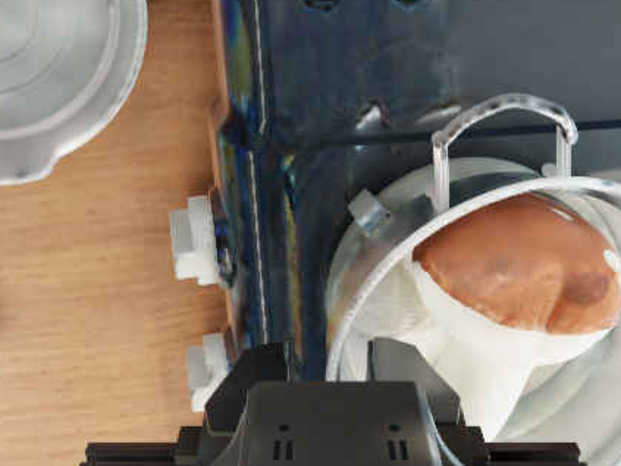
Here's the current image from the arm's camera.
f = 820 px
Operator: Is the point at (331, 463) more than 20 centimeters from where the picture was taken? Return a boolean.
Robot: false
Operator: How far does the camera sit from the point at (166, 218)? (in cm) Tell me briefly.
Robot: 26.8 centimeters or so.
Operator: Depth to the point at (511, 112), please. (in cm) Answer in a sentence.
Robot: It's about 22.7 centimeters away.
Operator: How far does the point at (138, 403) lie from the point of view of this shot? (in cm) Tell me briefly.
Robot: About 29.3 centimeters.
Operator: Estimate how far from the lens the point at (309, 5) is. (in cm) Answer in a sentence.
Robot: The point at (309, 5) sits about 20.6 centimeters away.
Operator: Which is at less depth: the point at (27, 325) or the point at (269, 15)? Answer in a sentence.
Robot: The point at (269, 15) is nearer the lens.
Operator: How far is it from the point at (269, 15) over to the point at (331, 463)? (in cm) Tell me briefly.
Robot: Somewhere around 12.8 centimeters.
